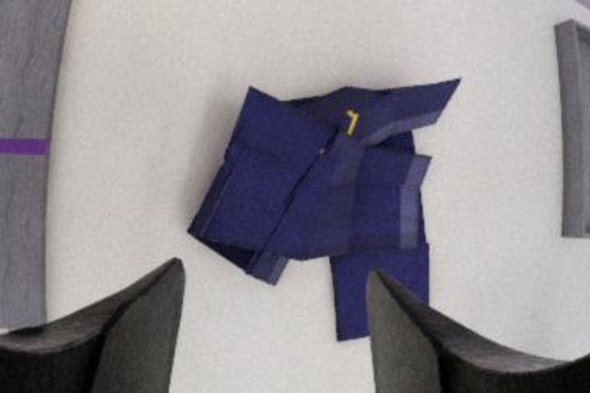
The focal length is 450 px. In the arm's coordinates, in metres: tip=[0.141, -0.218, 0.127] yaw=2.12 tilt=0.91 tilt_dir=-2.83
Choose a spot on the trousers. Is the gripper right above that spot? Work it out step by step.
Trousers: pixel (276, 207)
Spot straight below the gripper: (207, 231)
Error right in the picture ≈ 0.056 m
Error up in the picture ≈ 0.021 m
Picture right, in the arm's axes = (cos(yaw), sin(yaw)) = (cos(2.12), sin(2.12)) = (-0.522, 0.853)
Picture up, in the arm's axes = (-sin(yaw), cos(yaw)) = (-0.853, -0.522)
Move = error right × picture right + error up × picture up = 0.056 × (-0.522, 0.853) + 0.021 × (-0.853, -0.522) = (-0.047, 0.037) m
Target = tip + move = (0.141, -0.218) + (-0.047, 0.037) = (0.094, -0.181) m
Distance to move = √((-0.047)² + 0.037²) = 0.060 m
Lined up (within 0.02 m)? 0.060 ≥ 0.02, so no
